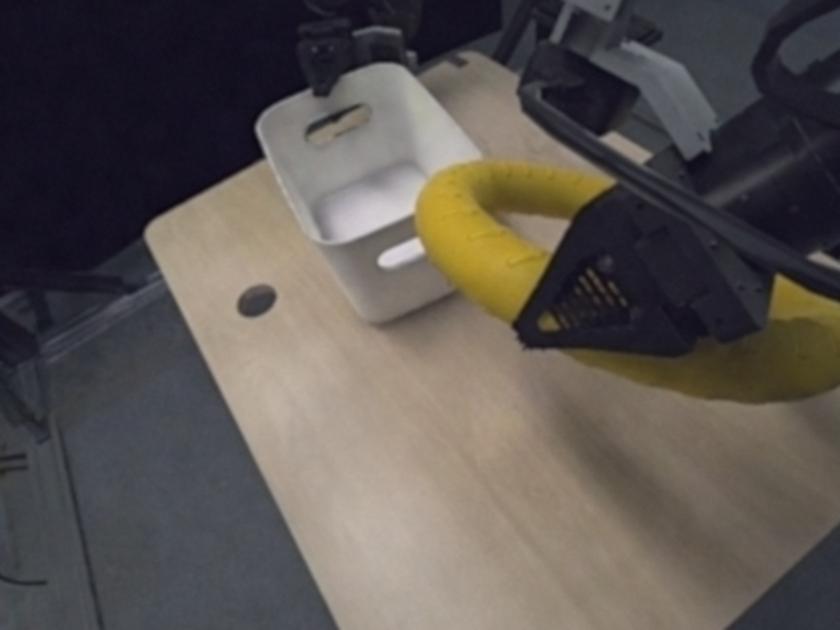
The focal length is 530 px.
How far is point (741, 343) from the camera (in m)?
0.228
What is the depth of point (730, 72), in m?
1.686
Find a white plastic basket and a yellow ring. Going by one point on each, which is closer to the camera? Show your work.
White plastic basket: at (364, 169), depth ≈ 72.1 cm
Yellow ring: at (520, 188), depth ≈ 40.9 cm
Comparison: 40.9 < 72.1
Closer: yellow ring
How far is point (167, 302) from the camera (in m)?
1.538
